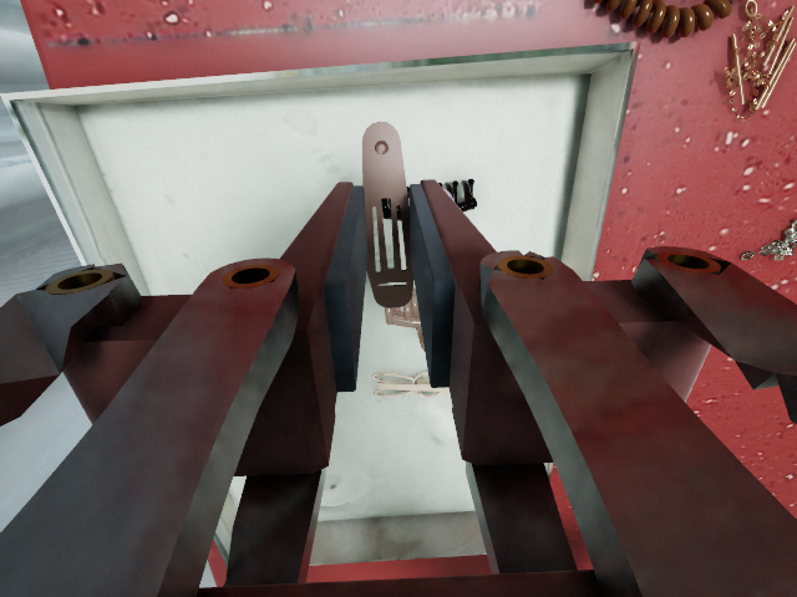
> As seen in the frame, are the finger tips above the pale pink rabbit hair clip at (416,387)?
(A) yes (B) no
A
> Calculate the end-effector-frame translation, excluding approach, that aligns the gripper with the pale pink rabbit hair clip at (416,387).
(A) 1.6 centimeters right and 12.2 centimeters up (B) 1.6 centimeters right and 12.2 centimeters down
B
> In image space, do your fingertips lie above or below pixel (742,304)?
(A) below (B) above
B
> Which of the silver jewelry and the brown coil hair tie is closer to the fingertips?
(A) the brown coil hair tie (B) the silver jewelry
A
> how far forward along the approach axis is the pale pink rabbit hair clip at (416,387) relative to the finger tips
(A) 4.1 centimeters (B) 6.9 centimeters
B
